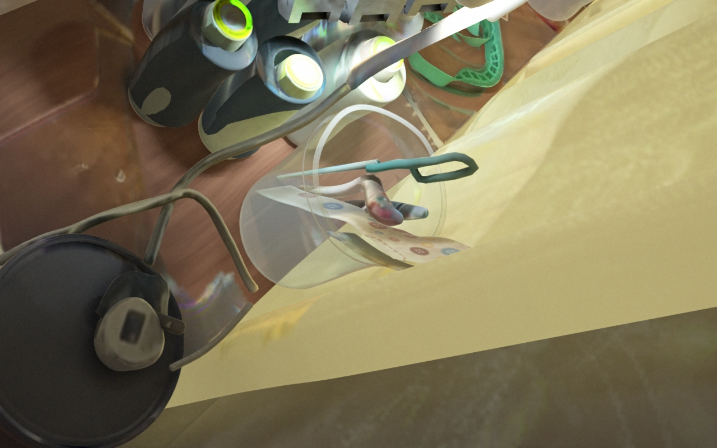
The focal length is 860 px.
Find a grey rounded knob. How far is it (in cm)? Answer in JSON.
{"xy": [129, 346], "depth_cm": 47.6}
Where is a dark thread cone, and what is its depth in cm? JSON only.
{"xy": [220, 27], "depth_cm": 51.6}
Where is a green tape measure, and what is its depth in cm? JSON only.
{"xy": [483, 74], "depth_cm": 79.7}
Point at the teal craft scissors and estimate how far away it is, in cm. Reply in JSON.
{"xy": [397, 163], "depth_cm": 59.1}
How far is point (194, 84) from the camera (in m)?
0.557
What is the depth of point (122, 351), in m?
0.473
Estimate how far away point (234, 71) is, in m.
0.538
